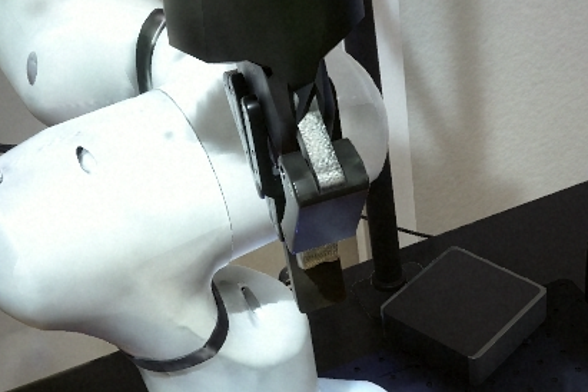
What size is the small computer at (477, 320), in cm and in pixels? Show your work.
Actual size ≈ 12.4 cm
Opposite edges: (407, 281), (520, 344)
Size in pixels = √((520 − 407)² + (344 − 281)²) = 129 px
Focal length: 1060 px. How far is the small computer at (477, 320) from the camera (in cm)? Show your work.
Distance = focal length × actual size ÷ size in pixels = 1060 × 12.4 ÷ 129 = 101.9 cm
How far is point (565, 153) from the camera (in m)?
1.91
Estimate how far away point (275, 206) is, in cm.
42.2
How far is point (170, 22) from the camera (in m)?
0.38
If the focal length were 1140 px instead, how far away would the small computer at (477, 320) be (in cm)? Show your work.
Distance = focal length × actual size ÷ size in pixels = 1140 × 12.4 ÷ 129 = 109.6 cm
